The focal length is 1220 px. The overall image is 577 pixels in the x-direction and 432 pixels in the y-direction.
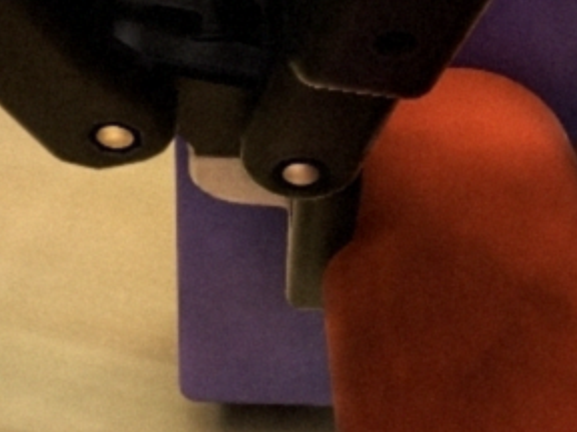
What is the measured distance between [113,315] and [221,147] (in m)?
0.103

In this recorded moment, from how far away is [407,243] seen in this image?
13.3cm

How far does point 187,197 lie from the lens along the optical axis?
174mm

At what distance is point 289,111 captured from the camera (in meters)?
0.113

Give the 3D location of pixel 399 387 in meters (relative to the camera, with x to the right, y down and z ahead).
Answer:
(0.010, 0.016, 0.116)

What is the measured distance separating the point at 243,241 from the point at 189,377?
2.6 cm

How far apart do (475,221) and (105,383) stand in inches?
3.78

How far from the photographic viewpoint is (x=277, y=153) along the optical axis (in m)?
0.120

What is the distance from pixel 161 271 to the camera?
0.241 metres

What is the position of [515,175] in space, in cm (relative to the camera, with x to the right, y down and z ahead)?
(2.6, -0.5, 14.0)

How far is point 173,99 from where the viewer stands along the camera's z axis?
0.117 meters

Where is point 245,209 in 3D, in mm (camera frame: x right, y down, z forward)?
(-6, -1, 175)

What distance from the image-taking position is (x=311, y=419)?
0.201m

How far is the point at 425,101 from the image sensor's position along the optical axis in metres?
0.158

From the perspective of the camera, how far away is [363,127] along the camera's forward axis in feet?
0.379
